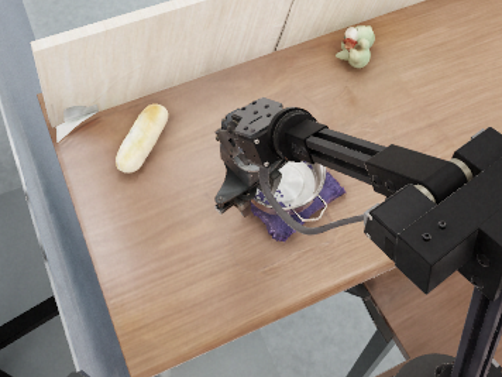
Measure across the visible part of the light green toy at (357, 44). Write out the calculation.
Actual span ~ 5.9 cm
Edges: (349, 64), (365, 26)
Span in the image = sqrt((365 - 349)**2 + (64 - 26)**2) = 41 px
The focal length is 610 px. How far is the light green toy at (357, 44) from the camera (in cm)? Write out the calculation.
Distance = focal length * actual span / span in the image = 610 * 5.9 / 41 = 87.8 cm
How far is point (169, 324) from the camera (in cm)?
66.6
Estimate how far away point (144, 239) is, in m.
0.711
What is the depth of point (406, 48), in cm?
89.7
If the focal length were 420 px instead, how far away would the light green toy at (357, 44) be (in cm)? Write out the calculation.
Distance = focal length * actual span / span in the image = 420 * 5.9 / 41 = 60.4 cm
